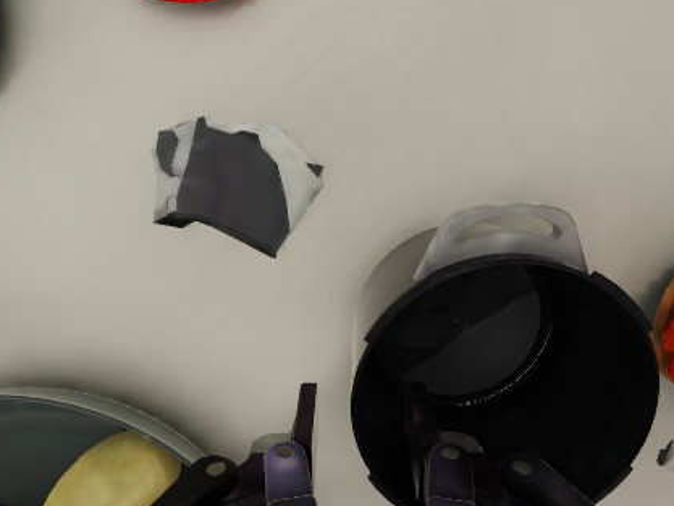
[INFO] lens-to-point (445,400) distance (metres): 0.27
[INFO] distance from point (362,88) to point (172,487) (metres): 0.18
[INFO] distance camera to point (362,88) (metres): 0.23
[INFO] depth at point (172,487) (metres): 0.13
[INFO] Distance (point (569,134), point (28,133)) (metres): 0.26
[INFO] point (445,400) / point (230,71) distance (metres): 0.20
